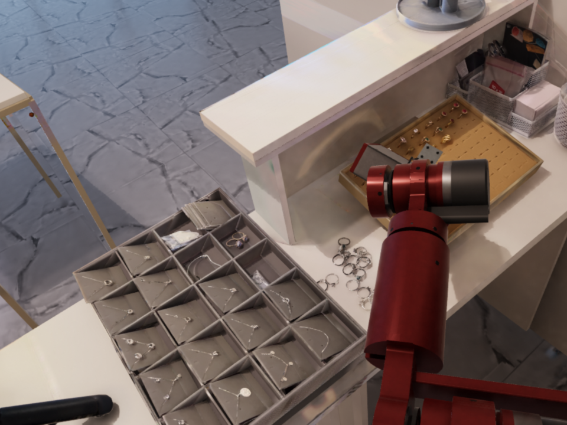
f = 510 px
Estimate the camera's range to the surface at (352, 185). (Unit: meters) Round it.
0.82 metres
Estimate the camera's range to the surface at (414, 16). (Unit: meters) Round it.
0.86 metres
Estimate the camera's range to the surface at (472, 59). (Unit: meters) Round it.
1.04 metres
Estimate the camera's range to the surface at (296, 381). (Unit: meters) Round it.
0.61 metres
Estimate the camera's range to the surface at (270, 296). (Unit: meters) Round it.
0.68 metres
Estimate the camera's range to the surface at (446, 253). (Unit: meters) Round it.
0.45 metres
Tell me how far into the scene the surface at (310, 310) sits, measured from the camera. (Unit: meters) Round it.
0.67 metres
